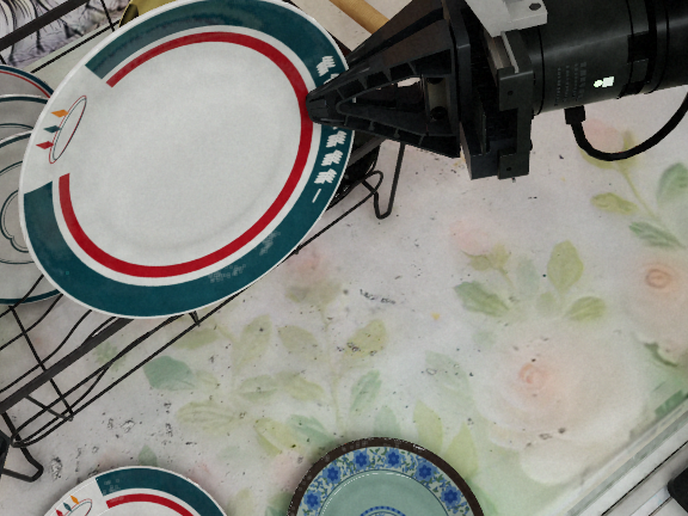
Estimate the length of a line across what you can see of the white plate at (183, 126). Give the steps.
True size ≈ 17.6 cm
Opposite edges: (55, 287), (318, 23)
Size in pixels = √((318 − 55)² + (287 − 23)²) = 373 px
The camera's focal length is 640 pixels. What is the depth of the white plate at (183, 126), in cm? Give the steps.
Distance from the camera = focal length × true size ÷ size in pixels = 640 × 17.6 ÷ 373 = 30.2 cm
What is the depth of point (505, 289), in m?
0.582
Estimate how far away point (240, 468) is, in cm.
53.0
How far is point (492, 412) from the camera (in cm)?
53.3
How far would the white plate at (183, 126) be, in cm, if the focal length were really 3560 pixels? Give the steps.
Distance from the camera = focal length × true size ÷ size in pixels = 3560 × 17.6 ÷ 373 = 168.0 cm
